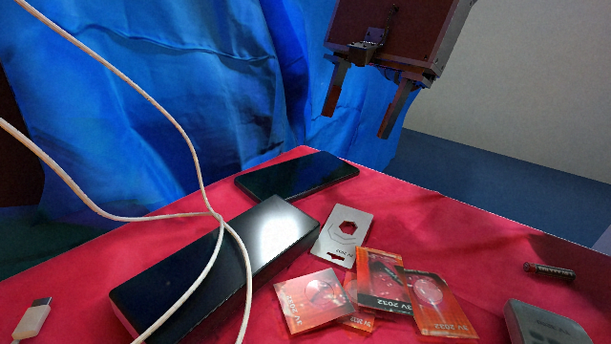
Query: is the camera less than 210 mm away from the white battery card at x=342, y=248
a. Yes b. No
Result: b.
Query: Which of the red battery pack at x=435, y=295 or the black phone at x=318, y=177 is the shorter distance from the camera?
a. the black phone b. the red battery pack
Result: b.
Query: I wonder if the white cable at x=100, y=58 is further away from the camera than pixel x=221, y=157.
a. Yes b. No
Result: b.
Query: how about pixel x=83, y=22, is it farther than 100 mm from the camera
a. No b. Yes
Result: b.
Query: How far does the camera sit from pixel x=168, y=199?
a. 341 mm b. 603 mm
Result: a.
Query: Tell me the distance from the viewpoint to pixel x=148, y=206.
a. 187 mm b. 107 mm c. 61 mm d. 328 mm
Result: d.
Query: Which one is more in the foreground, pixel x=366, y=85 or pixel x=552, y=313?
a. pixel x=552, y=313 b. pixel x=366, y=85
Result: a.
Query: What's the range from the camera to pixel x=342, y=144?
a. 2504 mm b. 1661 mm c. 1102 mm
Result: c.
